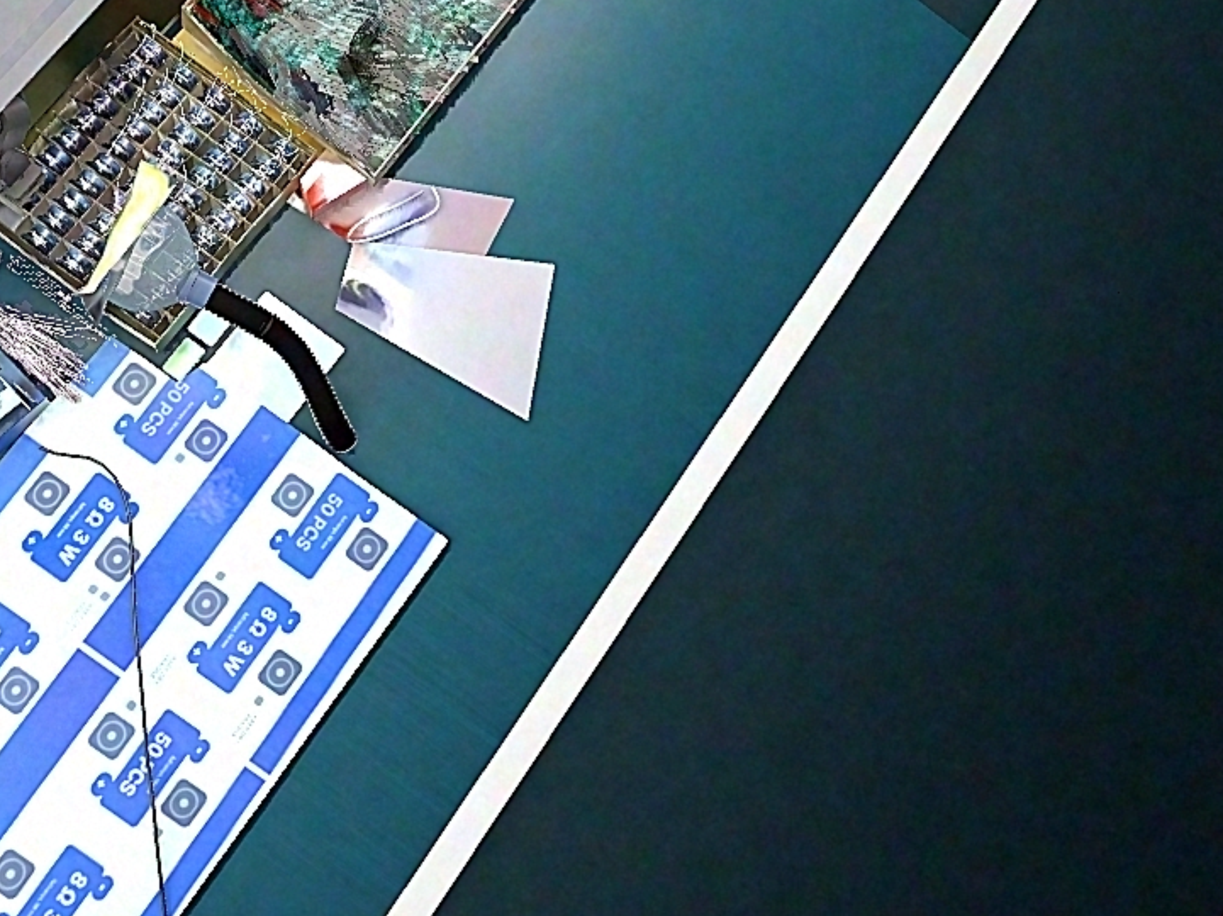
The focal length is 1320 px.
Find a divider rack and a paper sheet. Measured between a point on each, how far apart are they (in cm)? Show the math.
Divider rack: pixel (5, 214), depth: about 227.9 cm
Paper sheet: pixel (491, 335), depth: about 240.1 cm
Difference in the image plane: about 85.8 cm
Depth difference = 240.1 - 227.9 = 12.2 cm
Straight-line distance = sqrt(difference in the image plane^2 + depth difference^2) = sqrt(85.8^2 + 12.2^2) = 86.7 cm
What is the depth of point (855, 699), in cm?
240.4
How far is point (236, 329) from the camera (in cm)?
231.7
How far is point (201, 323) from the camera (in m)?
2.302
